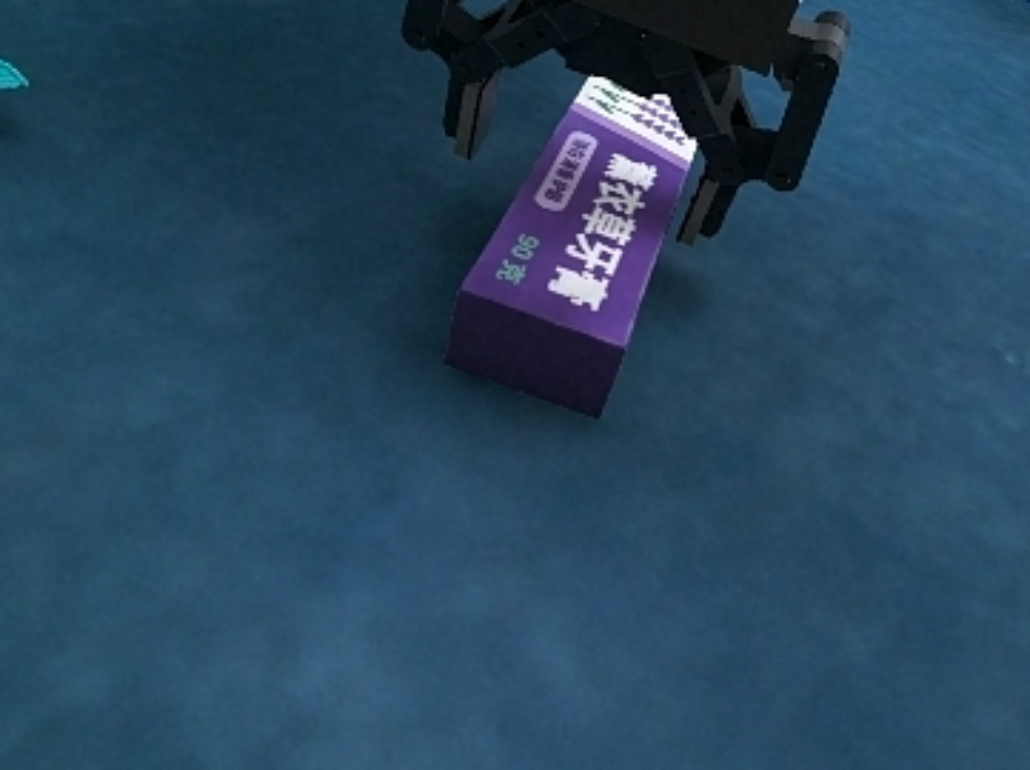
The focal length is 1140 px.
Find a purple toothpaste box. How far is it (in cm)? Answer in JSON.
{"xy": [543, 326], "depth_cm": 35.4}
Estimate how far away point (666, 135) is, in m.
0.47
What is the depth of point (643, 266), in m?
0.39
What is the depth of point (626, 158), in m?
0.45
